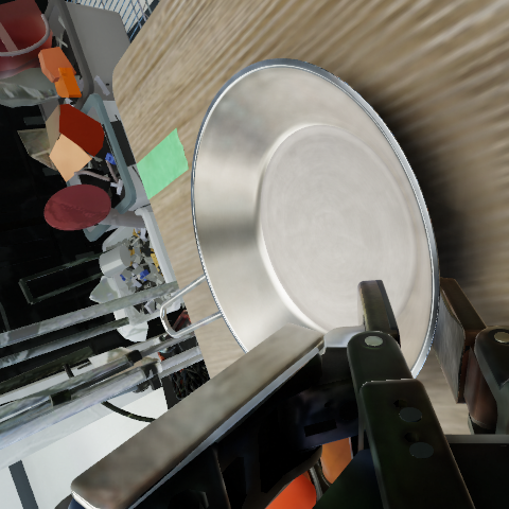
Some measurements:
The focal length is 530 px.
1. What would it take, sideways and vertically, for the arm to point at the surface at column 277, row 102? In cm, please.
Left: 4.3 cm; up: 6.0 cm
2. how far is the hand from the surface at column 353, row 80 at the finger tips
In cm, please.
8.4 cm
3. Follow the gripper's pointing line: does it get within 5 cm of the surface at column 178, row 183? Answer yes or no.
No
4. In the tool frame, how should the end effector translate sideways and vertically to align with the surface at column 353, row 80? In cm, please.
Left: 1.5 cm; up: 6.9 cm
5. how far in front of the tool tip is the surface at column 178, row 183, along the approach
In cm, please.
14.4 cm
